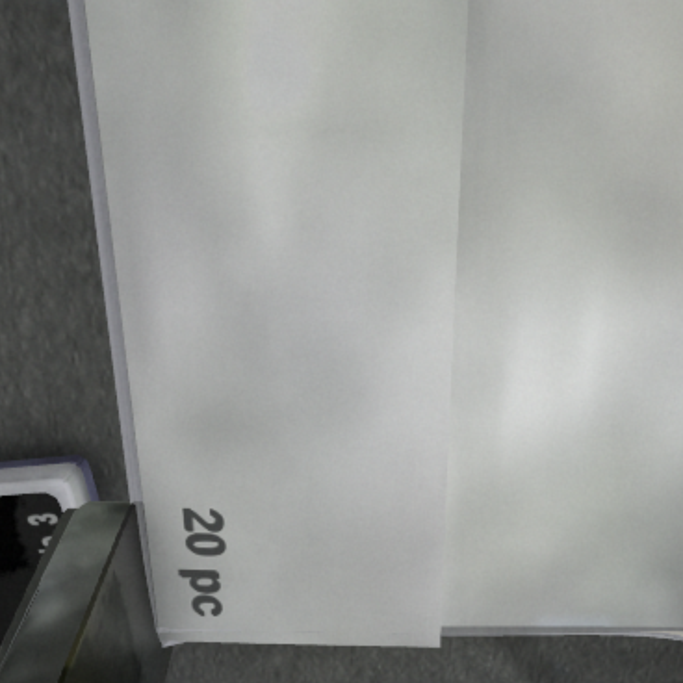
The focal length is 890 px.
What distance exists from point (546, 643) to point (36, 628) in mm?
187

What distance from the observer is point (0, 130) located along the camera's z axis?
203mm

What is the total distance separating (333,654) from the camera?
0.804 feet

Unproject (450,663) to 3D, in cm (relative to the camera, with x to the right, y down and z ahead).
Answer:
(3.0, 9.0, 24.2)

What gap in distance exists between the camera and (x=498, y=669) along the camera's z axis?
0.779 feet

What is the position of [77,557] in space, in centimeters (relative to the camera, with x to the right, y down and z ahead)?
(-2.6, 2.1, 8.8)

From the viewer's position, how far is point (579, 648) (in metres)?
0.238

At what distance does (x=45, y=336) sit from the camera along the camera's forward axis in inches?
8.60

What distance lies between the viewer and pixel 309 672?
248 millimetres

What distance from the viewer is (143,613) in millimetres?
96

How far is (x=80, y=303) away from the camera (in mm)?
215

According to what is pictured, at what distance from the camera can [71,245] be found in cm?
21.0

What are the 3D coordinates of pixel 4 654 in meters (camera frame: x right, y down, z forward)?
(-0.030, 0.028, 0.081)

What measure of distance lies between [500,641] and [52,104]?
16.9cm
